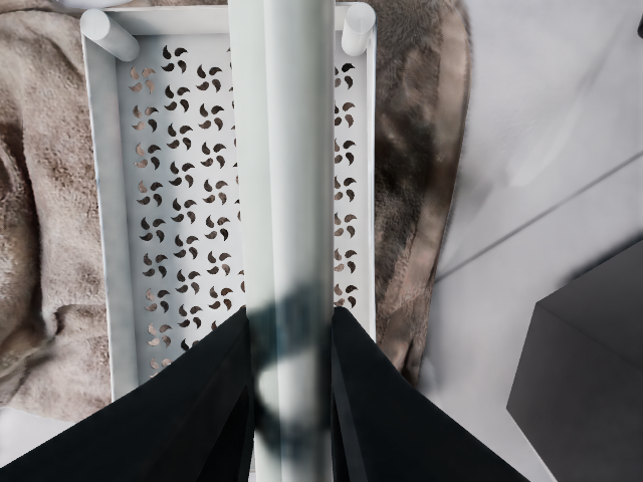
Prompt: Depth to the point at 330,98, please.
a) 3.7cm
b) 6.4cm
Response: b)

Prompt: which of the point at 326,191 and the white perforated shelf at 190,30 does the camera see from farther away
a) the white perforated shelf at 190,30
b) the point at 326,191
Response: a)

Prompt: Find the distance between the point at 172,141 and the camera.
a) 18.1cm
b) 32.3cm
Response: b)

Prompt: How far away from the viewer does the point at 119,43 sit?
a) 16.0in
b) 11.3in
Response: b)

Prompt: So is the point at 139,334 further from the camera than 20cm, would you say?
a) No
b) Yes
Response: b)

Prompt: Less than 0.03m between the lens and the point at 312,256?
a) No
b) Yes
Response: a)

